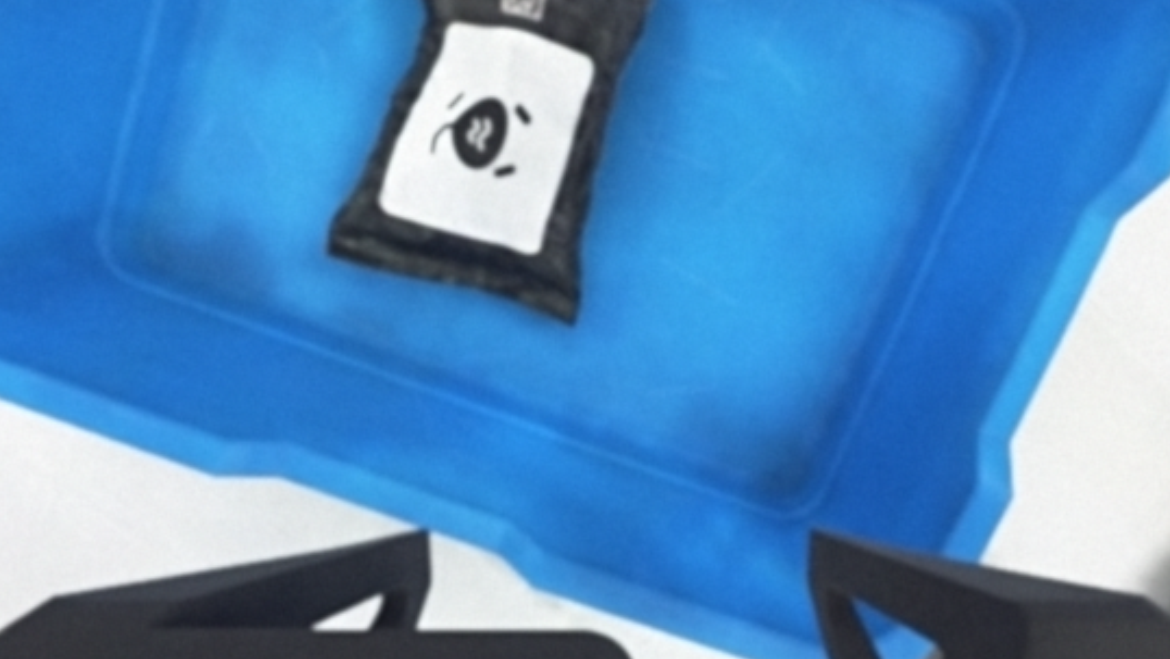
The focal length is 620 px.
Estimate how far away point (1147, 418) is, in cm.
24.4
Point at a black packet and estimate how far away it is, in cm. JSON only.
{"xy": [468, 105], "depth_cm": 19.8}
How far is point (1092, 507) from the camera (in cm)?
25.0
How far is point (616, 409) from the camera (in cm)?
24.1
